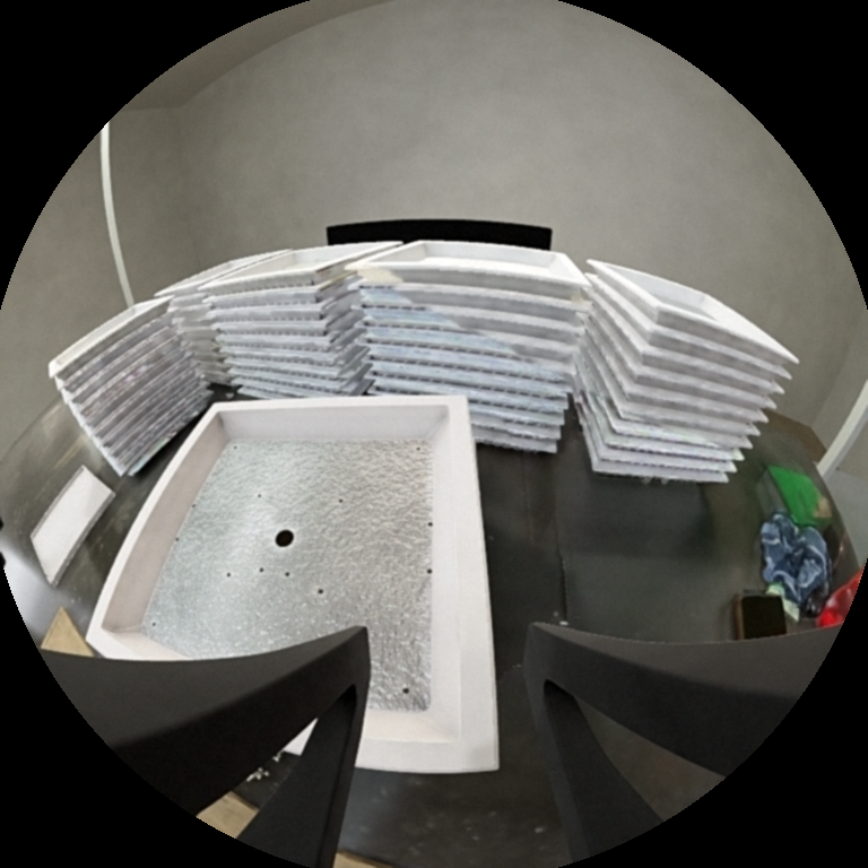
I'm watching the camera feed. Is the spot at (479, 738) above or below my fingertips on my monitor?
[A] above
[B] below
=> [B] below
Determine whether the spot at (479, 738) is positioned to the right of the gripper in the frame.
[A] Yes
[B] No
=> [A] Yes
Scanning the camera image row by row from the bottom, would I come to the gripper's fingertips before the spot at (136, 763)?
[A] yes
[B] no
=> [B] no
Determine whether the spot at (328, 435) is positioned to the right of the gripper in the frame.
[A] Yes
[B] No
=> [B] No
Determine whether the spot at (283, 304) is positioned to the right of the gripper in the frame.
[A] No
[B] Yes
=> [A] No
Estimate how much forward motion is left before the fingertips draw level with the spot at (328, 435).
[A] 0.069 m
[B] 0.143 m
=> [B] 0.143 m
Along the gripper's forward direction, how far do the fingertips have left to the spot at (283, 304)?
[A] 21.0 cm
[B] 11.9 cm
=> [A] 21.0 cm
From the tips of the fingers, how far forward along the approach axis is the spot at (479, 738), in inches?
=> 0.3 in.
